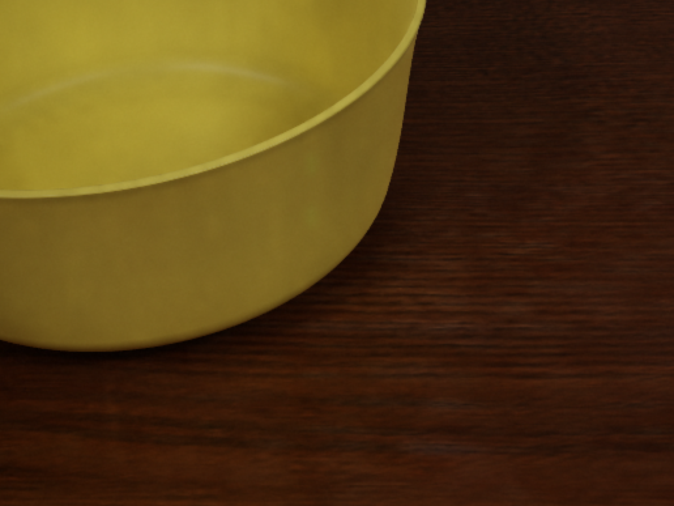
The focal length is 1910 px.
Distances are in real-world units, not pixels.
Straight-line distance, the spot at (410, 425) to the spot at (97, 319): 2 inches.
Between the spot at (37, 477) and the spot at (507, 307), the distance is 4 inches.
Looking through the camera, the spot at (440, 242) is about 15 inches away.
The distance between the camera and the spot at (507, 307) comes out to 14 inches.
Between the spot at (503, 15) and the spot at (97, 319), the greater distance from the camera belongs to the spot at (503, 15).
